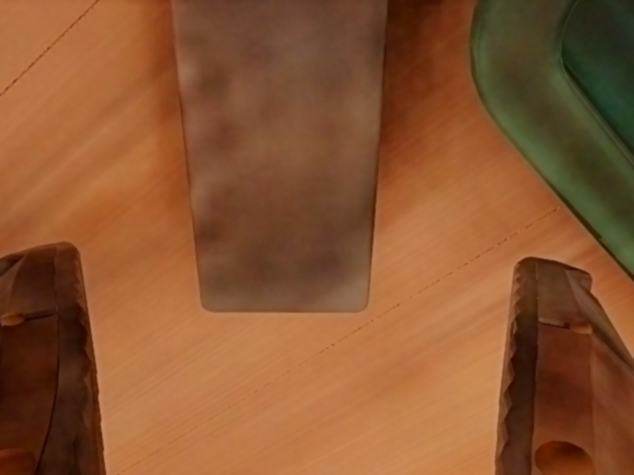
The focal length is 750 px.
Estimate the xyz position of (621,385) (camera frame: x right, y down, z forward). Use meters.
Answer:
(0.044, 0.021, 0.107)

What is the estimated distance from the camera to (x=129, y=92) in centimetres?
23.0

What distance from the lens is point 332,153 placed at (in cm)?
20.5

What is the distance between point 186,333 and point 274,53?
5.43 inches

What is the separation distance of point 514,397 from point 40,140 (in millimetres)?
188

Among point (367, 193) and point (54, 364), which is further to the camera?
point (367, 193)

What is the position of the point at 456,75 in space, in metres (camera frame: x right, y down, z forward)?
(0.042, -0.049, 0.228)

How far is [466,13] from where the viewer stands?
217 millimetres

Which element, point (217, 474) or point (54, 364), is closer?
point (54, 364)

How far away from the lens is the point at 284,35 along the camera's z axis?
0.606 feet

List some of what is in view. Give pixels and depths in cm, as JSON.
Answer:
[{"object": "grey block", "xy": [273, 92], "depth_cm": 19.4}]

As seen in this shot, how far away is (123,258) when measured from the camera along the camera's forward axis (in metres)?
0.27

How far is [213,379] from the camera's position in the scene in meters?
0.30

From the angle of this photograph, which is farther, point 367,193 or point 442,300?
point 442,300

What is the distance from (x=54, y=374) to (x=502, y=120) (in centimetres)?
9.8

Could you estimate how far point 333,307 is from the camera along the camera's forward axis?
9.35 inches

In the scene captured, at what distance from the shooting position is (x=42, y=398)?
94 mm
